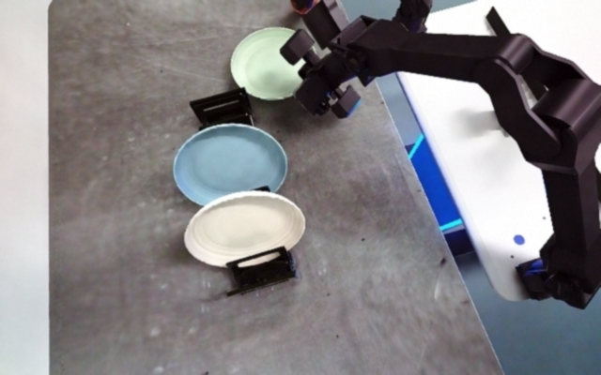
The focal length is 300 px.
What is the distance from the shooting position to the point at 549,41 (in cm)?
66.8

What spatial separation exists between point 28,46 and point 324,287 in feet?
2.924

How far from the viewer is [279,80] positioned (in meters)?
0.699

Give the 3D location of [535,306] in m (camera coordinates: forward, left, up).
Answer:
(1.216, -0.940, -0.475)

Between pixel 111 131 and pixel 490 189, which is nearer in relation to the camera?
pixel 490 189

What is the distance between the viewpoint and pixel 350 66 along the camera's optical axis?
17.66 inches

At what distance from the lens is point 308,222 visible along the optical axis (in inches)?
24.07

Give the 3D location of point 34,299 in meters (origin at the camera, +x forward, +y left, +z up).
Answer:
(0.564, 0.493, -0.208)

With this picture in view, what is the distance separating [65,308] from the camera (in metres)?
0.582

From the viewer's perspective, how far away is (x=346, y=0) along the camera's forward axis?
1785 mm

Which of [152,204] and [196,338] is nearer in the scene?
[196,338]

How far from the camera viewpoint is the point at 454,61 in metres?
0.341

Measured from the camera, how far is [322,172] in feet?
2.115

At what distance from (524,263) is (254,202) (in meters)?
0.491

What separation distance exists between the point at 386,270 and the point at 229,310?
0.303m

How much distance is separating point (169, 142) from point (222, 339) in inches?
16.98

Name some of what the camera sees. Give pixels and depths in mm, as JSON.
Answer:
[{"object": "black plate rack", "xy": [279, 273], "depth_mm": 573}, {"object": "cream plate", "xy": [226, 226], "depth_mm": 512}]

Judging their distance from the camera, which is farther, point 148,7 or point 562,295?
point 148,7
